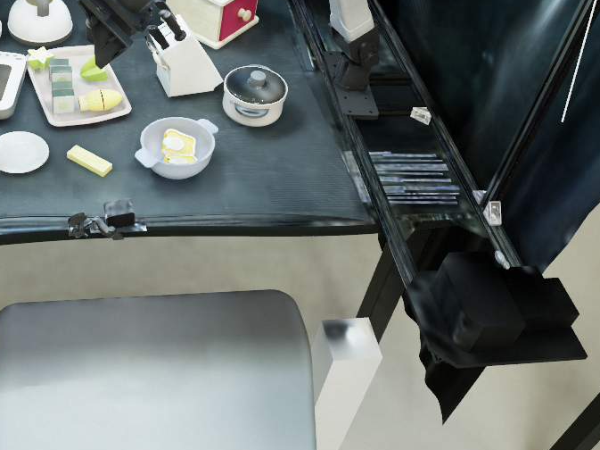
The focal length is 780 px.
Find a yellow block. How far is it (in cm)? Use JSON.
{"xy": [77, 154], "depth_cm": 128.9}
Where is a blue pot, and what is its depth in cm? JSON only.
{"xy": [153, 149], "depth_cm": 131.4}
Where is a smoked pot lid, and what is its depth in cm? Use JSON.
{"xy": [258, 83], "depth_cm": 137.6}
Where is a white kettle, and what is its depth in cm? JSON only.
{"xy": [37, 13], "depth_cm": 147.6}
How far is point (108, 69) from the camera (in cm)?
146.4
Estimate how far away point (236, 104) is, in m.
1.37
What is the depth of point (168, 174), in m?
1.25
